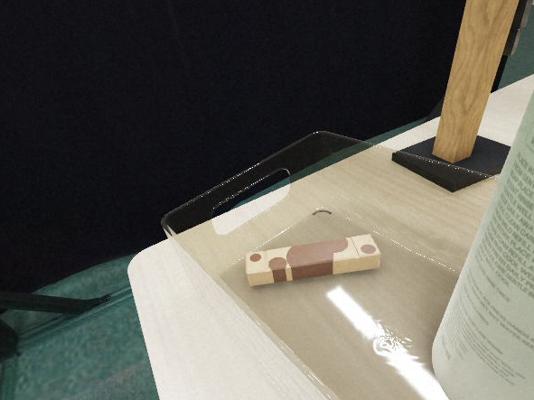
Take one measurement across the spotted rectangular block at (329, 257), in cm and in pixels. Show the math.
Actual size: about 9.6 cm
Opposite edges: (245, 270), (379, 250)
Size in pixels = sqrt((379 - 245)^2 + (270 - 250)^2) = 135 px
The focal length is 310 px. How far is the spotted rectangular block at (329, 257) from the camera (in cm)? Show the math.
Depth = focal length * actual size / size in pixels = 310 * 9.6 / 135 = 22.0 cm
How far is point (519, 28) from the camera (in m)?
0.23
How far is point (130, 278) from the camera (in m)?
0.29
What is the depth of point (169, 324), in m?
0.24
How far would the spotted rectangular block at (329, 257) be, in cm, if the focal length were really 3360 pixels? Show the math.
Depth = focal length * actual size / size in pixels = 3360 * 9.6 / 135 = 238.9 cm
